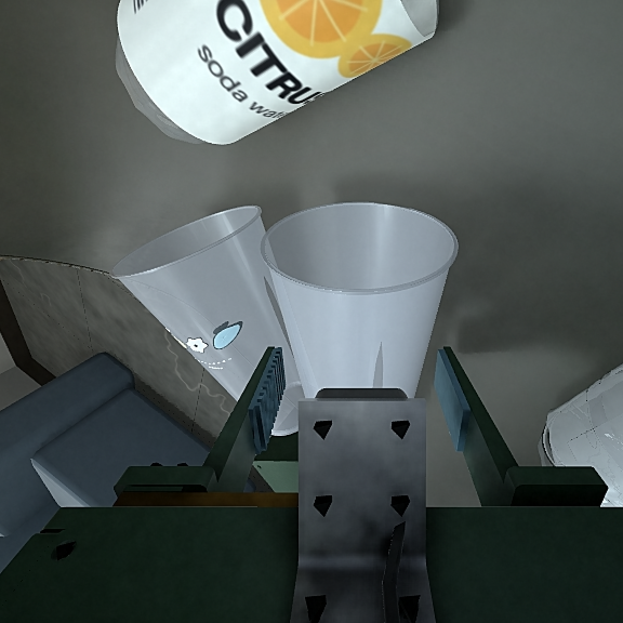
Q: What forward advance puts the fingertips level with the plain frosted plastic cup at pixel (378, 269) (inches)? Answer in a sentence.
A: In the pointing direction, the distance still to close between the jaws and the plain frosted plastic cup at pixel (378, 269) is 1.4 in.
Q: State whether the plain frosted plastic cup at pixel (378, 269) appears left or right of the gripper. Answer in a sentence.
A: For alignment with the plain frosted plastic cup at pixel (378, 269), the direction of travel is right.
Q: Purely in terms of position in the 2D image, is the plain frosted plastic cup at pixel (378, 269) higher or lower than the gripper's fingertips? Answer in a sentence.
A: In the 2D image, the plain frosted plastic cup at pixel (378, 269) appears higher than the gripper's fingertips.
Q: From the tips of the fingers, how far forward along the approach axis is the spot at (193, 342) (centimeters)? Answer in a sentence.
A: The forward offset of the spot at (193, 342) from the gripper's fingertips along the tool axis is 1.1 cm.
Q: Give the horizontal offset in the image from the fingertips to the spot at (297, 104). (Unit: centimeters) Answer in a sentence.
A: The lateral offset of the spot at (297, 104) from the gripper fingertips is 2.4 cm left.
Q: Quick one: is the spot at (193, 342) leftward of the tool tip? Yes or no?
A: Yes
